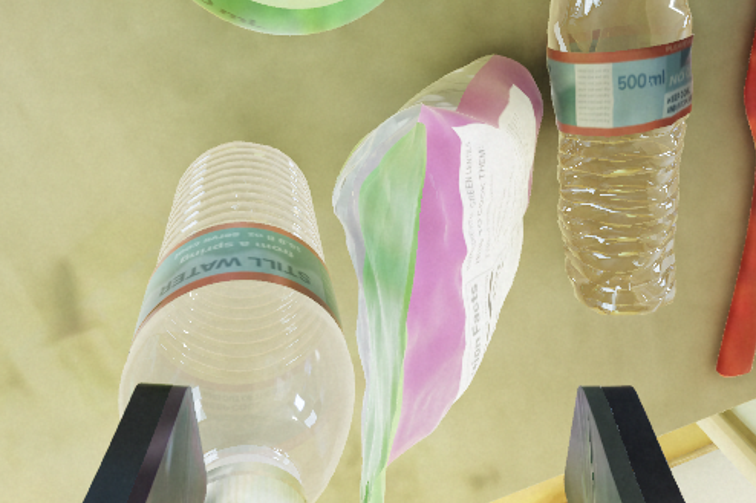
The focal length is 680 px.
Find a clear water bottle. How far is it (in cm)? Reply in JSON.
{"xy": [602, 17], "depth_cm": 27.5}
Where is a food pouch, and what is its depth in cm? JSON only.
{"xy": [409, 173], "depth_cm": 12.4}
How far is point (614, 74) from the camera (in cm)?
28.0
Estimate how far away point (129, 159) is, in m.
0.30
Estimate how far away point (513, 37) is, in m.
0.32
